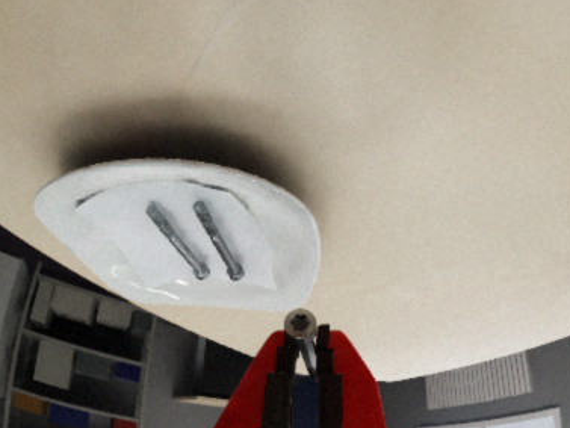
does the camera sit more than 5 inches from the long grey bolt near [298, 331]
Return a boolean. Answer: false
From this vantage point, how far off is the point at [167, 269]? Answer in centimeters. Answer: 21.3 centimeters
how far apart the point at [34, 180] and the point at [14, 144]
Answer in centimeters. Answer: 3.1 centimeters
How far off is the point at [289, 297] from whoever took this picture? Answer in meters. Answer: 0.207 meters
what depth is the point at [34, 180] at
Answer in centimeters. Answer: 16.5 centimeters
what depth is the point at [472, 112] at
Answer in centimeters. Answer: 11.4 centimeters
